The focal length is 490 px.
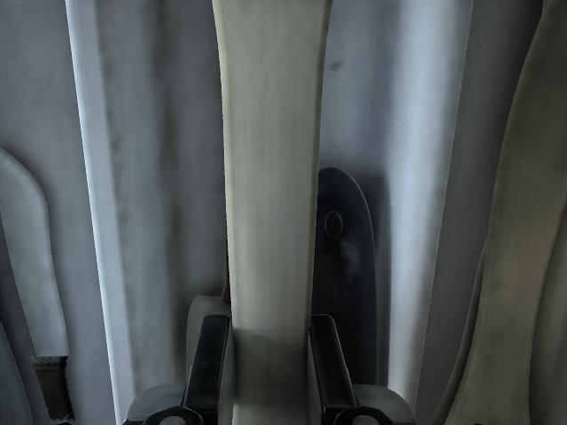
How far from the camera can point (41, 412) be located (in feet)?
0.697

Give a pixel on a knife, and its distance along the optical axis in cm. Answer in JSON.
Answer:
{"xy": [29, 227], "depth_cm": 17.6}

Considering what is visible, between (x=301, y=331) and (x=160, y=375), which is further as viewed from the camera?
(x=160, y=375)

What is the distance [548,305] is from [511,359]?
0.021 metres

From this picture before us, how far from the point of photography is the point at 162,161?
0.566 ft

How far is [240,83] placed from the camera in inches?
4.19

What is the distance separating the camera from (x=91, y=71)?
0.125 m

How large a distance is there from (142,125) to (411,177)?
85 millimetres

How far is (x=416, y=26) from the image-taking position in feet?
0.479

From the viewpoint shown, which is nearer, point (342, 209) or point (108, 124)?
point (108, 124)

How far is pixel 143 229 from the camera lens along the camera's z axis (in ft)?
0.516

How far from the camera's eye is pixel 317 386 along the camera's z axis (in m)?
0.105

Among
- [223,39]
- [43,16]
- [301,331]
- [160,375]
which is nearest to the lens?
[223,39]

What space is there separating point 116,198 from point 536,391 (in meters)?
0.151

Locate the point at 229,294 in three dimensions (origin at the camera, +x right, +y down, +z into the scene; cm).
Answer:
(-2.1, 3.1, 18.4)

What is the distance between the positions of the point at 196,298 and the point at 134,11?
10.4 centimetres

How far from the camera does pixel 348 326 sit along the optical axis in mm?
171

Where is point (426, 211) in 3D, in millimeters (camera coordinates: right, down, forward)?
(42, 0, 144)
